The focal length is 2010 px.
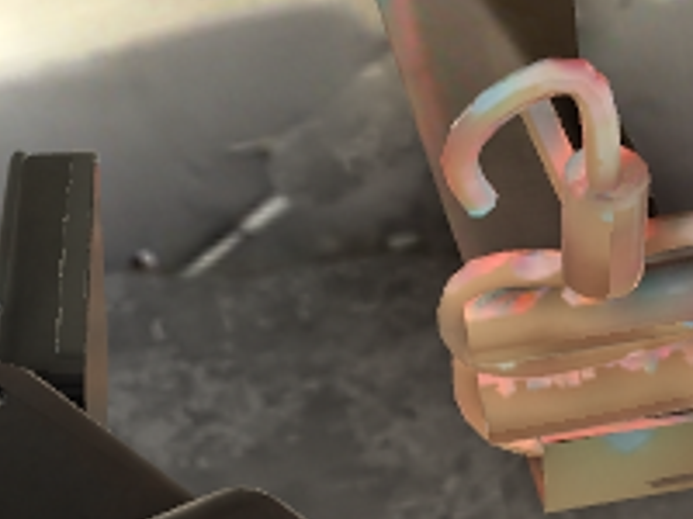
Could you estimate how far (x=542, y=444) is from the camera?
0.42 meters

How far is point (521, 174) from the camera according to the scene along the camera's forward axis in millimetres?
387

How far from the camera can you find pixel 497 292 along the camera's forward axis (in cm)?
38.0

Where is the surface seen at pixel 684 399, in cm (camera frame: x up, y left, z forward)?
(-2.8, -6.6, 39.6)

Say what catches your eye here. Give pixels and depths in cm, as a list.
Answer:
- brown strap (552, 188): 38.8 cm

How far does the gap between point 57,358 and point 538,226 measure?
0.27 metres

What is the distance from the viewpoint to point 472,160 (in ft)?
1.14

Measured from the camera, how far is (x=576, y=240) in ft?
1.19

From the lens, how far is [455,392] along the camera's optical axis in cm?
40.9

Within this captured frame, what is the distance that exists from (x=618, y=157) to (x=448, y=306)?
4.9 centimetres

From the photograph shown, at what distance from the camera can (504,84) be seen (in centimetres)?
33.6

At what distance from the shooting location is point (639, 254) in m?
0.37

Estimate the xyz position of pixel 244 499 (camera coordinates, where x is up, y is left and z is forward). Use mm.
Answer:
(-12, 5, 102)

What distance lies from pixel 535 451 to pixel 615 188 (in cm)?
8.4
